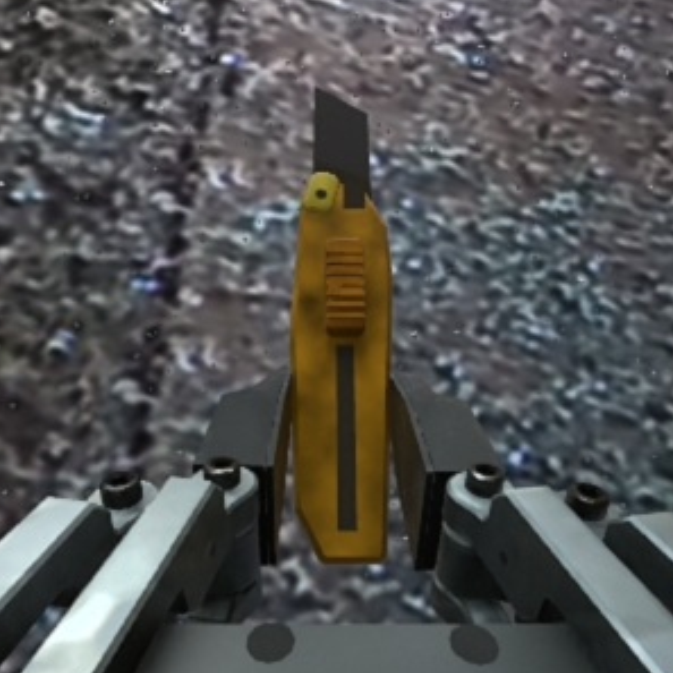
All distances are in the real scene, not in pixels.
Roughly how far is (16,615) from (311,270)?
107 mm

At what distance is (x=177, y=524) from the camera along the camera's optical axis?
0.170 feet

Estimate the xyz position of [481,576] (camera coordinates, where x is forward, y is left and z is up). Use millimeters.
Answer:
(71, -21, -35)

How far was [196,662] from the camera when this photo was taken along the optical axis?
4.3 centimetres

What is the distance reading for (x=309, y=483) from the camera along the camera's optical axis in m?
0.115

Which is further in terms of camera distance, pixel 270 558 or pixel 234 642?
pixel 270 558

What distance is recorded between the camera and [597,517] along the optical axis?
6.6 cm

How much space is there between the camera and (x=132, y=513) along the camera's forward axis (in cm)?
6.4

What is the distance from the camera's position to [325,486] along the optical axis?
0.377ft

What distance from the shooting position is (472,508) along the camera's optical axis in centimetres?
6.8

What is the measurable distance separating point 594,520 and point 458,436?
2.8 centimetres

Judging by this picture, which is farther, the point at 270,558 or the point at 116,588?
the point at 270,558

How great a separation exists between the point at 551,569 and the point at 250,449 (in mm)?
48

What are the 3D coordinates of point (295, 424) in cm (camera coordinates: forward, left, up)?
(12.2, 1.0, -2.3)

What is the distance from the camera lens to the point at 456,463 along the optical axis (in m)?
0.081

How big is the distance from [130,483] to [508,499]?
1.87 inches

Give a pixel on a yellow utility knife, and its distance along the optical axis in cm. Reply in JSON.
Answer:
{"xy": [359, 252], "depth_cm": 13.5}

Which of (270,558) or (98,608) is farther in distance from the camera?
(270,558)
